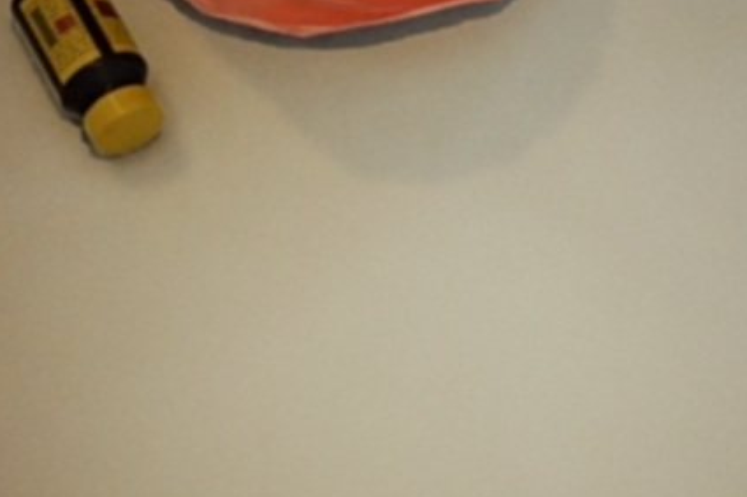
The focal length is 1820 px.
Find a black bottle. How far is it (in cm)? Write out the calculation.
Position in the image: (90, 27)
Opposite edges: (35, 59), (117, 14)
Size in the image = √((117 − 35)² + (59 − 14)²) = 94 px
Physical size ≈ 5.1 cm
Distance = focal length × physical size ÷ size in the image = 1820 × 5.1 ÷ 94 = 98.7 cm
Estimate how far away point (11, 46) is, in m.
1.032
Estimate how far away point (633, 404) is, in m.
0.977
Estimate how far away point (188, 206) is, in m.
1.000
